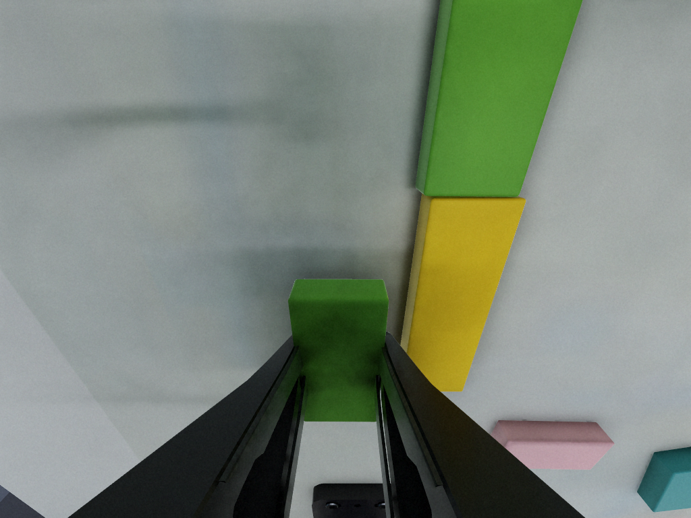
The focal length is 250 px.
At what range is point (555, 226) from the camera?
9.8 cm

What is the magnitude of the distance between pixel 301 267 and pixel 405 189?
5.2 centimetres

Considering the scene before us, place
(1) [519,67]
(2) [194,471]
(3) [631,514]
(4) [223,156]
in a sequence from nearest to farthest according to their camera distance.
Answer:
(2) [194,471]
(1) [519,67]
(4) [223,156]
(3) [631,514]

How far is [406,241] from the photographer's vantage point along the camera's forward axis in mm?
101

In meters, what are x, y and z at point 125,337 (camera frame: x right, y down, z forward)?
(-0.110, 0.039, 0.125)

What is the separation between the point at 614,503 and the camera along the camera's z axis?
20.9 centimetres

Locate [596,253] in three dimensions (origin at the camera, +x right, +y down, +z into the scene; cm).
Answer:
(10.4, -0.2, 10.3)

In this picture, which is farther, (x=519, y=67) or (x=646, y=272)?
(x=646, y=272)

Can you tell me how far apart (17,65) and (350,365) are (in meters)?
0.139

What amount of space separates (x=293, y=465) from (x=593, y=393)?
174 mm

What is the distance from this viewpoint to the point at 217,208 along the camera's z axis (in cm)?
9.5

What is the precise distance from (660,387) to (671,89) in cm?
16.1

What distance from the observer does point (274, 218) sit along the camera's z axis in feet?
0.316

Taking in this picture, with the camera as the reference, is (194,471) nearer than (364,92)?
Yes

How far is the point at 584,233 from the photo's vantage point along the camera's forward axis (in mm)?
99

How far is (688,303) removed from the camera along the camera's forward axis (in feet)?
0.377

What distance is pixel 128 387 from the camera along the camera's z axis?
142 mm
